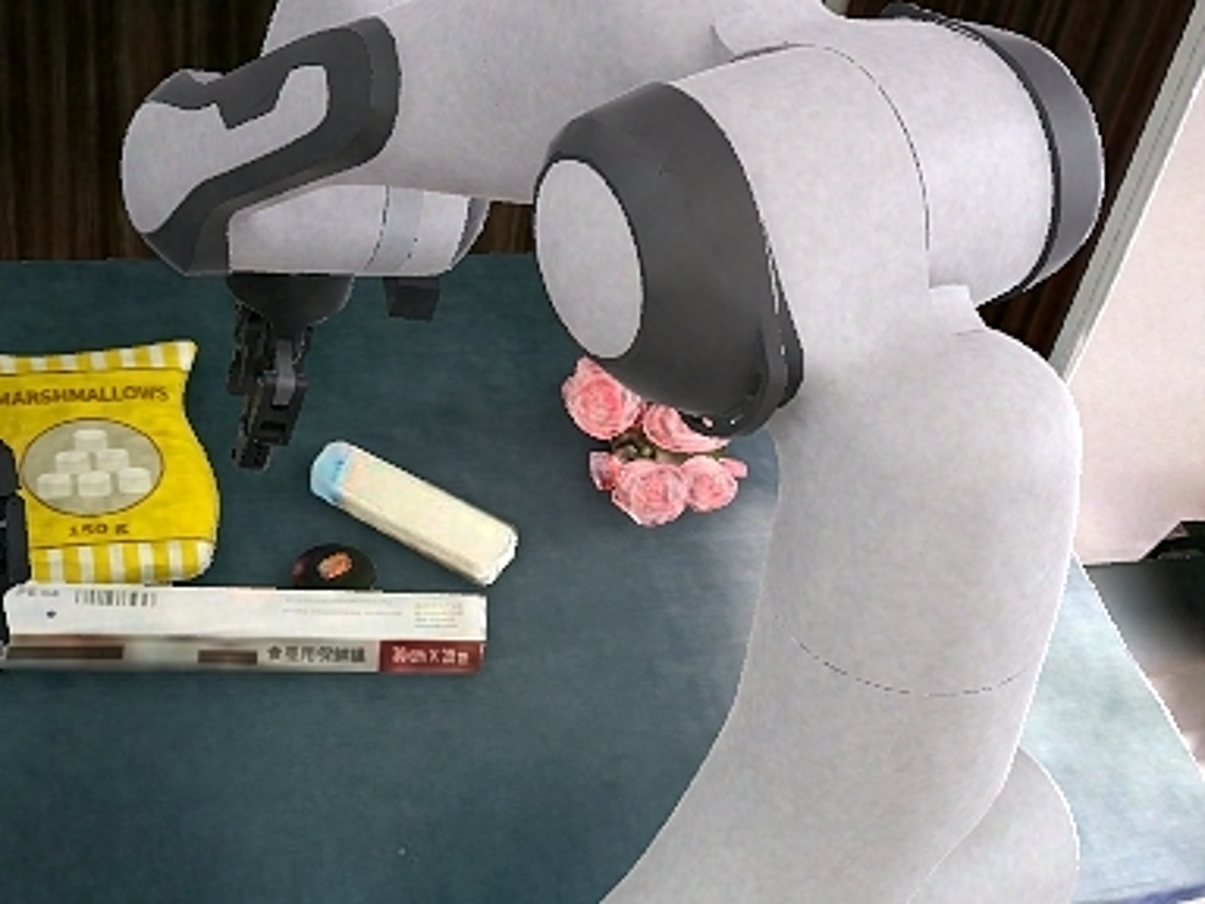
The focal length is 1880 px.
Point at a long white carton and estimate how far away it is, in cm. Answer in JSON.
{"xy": [296, 626], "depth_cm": 125.9}
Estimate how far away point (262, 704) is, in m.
1.25
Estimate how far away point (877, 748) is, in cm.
67.4
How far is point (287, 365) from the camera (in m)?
1.10
